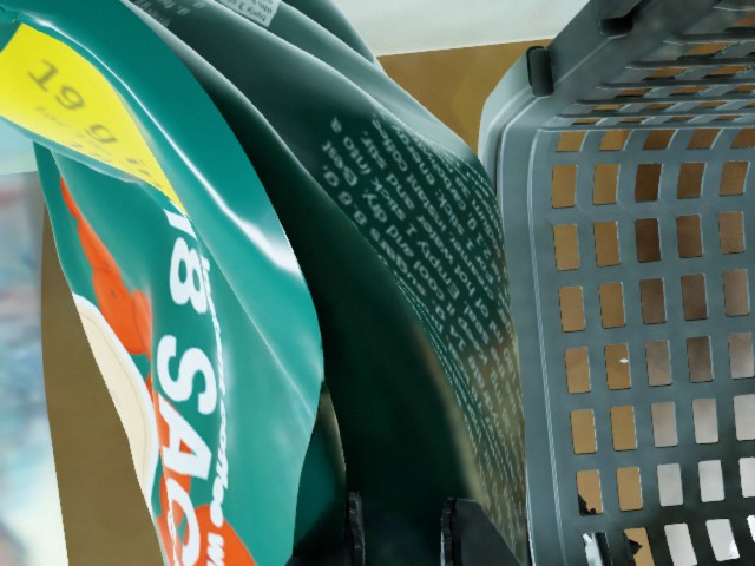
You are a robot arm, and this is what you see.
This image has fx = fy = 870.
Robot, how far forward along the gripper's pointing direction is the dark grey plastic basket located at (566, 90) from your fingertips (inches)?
10.4 inches
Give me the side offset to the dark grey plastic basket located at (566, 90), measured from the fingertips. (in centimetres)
right: 6.4 centimetres
